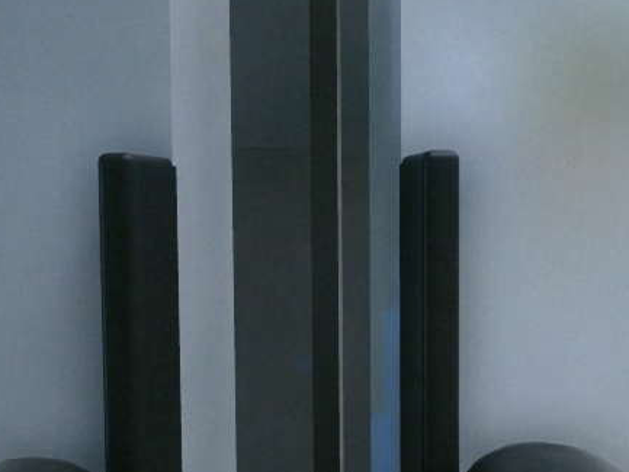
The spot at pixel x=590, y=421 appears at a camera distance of 0.102m.
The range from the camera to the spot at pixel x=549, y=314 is 0.101m.
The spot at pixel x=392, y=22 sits 0.102m from the camera.
